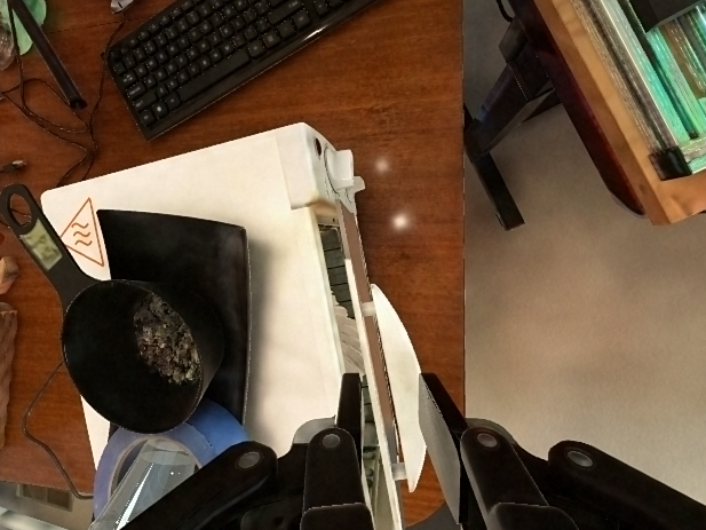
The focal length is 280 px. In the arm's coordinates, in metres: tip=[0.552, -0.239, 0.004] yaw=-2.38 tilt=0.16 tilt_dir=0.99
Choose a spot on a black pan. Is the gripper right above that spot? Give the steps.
Black pan: pixel (113, 385)
Spot straight below the gripper: (392, 328)
Offset right in the image ~ -0.170 m
Offset up in the image ~ -0.030 m
Image right, in the arm's axes = (cos(yaw), sin(yaw)) = (cos(-2.38), sin(-2.38)) = (-0.724, -0.690)
Image up, in the arm's axes = (-sin(yaw), cos(yaw)) = (0.690, -0.724)
Move = offset right * image right + offset up * image up = -0.170 * (-0.724, -0.690) + (-0.030) * (0.690, -0.724) = (0.102, 0.139) m
New position = tip + move = (0.552, -0.239) + (0.102, 0.139) = (0.654, -0.100) m
Distance to move = sqrt(0.102**2 + 0.139**2) = 0.172 m
Lined up (within 0.02 m)? 0.172 >= 0.02, so no
